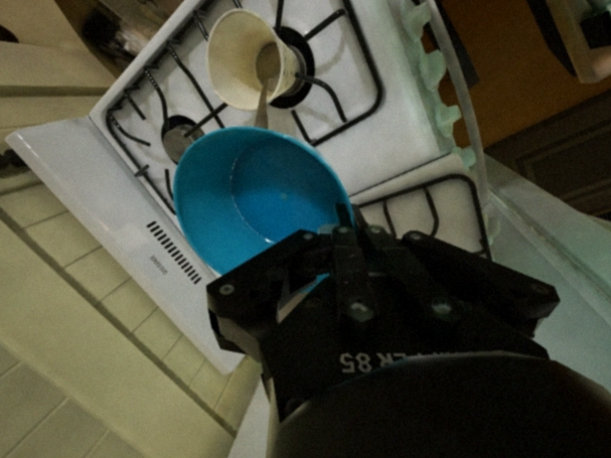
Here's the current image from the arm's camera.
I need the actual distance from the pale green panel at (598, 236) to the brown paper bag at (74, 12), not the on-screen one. 106.5 centimeters
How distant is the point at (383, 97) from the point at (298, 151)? 22.7 centimeters
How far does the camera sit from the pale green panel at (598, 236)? 42.8 centimeters
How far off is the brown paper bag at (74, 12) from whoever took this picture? 49.3 centimeters
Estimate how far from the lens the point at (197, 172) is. 16.8 centimeters
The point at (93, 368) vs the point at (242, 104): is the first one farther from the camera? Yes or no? yes
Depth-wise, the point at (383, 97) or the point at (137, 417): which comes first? the point at (383, 97)
